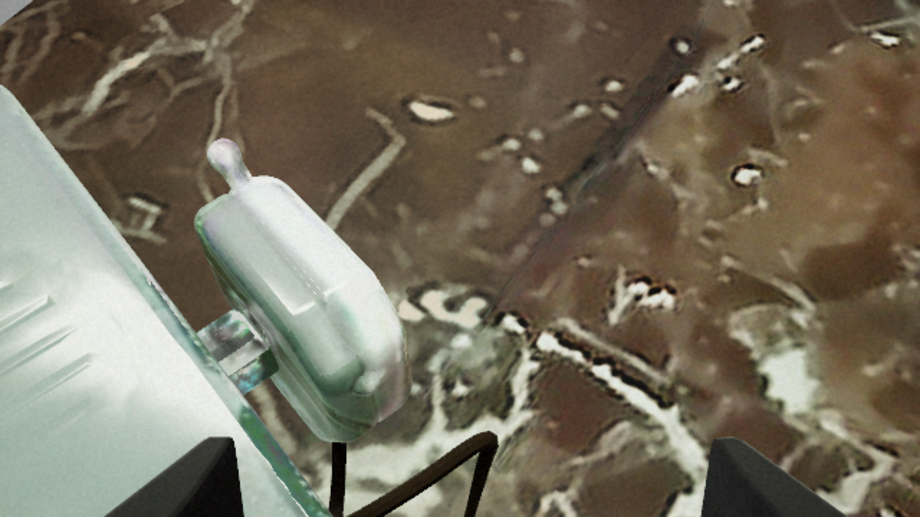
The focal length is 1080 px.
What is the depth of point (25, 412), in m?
0.16
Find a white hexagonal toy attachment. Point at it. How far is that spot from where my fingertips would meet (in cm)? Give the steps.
Where the fingertips would meet: pixel (472, 482), depth ~ 12.0 cm
White hexagonal toy attachment: pixel (270, 233), depth ~ 19.2 cm
Ahead = object depth - fingertip depth = 19.2 - 12.0 = 7.2 cm
Right of the fingertips ~ -3.5 cm
Down from the fingertips ~ -2.9 cm
Straight-line distance = sqrt(ahead**2 + right**2 + down**2) = sqrt(7.2**2 + (-3.5)**2 + (-2.9)**2) = 8.5 cm
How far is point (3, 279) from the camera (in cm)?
16.6
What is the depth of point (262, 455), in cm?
15.7
